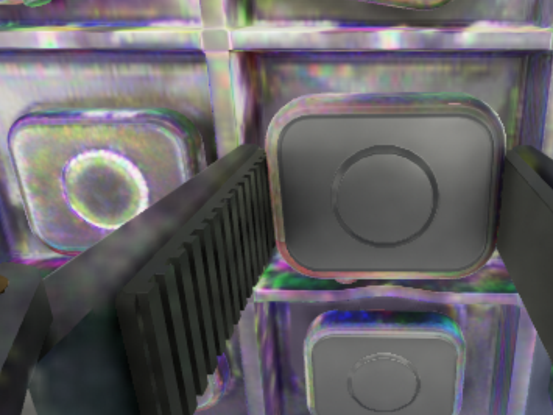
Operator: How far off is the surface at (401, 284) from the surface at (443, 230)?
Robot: approximately 3.6 centimetres
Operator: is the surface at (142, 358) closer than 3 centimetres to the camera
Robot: no
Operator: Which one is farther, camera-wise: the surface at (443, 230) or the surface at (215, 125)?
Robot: the surface at (215, 125)
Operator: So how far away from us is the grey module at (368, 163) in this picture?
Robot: approximately 9.7 centimetres
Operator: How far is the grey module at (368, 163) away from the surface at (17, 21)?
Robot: approximately 9.8 centimetres
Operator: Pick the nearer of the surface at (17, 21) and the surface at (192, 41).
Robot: the surface at (192, 41)
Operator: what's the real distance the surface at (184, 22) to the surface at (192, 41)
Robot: approximately 1.8 centimetres
